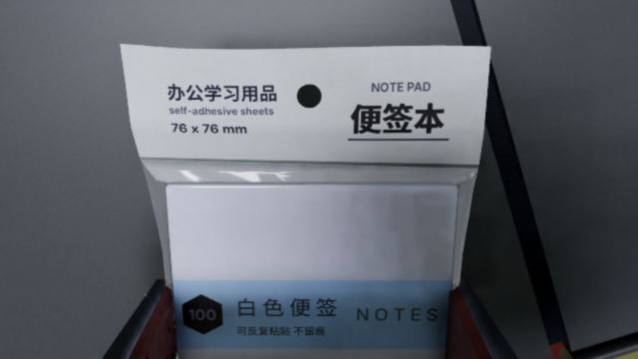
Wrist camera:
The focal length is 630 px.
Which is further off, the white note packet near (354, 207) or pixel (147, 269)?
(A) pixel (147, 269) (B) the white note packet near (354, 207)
A

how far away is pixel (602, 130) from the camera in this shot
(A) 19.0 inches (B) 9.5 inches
B

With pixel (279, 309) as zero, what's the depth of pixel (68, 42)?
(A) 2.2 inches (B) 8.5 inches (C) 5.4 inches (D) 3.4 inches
A

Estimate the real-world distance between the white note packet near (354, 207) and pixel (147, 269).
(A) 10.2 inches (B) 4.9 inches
B

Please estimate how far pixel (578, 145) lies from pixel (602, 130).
0.4 inches

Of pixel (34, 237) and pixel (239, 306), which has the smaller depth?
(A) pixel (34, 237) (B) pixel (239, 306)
B

